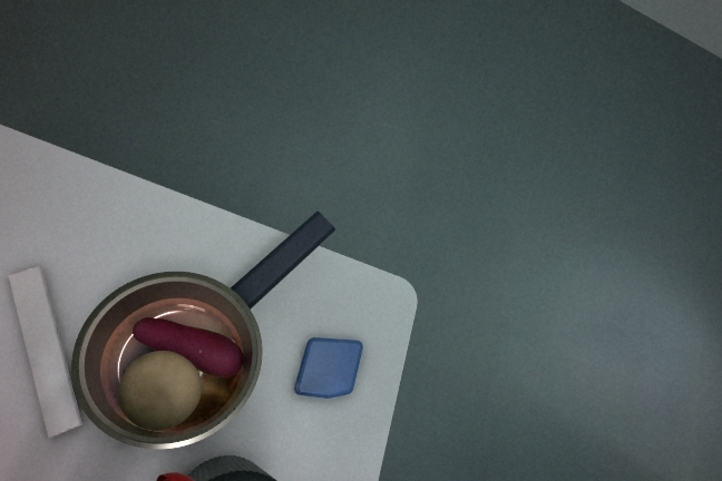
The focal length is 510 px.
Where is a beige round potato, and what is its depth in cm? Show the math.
Location: (164, 382)
Edge pixels: (131, 363), (187, 418)
Span in the image = √((187 - 131)² + (418 - 363)²) = 78 px
True span ≈ 7.7 cm
Depth = focal length × true span / span in the image = 510 × 7.7 / 78 = 50.3 cm
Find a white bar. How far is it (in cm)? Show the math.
Location: (49, 369)
Edge pixels: (23, 270), (65, 431)
Span in the image = √((65 - 23)² + (431 - 270)²) = 166 px
True span ≈ 16.9 cm
Depth = focal length × true span / span in the image = 510 × 16.9 / 166 = 51.9 cm
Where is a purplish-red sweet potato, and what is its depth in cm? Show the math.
Location: (176, 337)
Edge pixels: (139, 319), (241, 367)
Span in the image = √((241 - 139)² + (367 - 319)²) = 113 px
True span ≈ 11.5 cm
Depth = focal length × true span / span in the image = 510 × 11.5 / 113 = 51.9 cm
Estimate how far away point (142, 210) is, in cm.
59.7
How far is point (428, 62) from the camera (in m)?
1.81
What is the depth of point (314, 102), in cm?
159.6
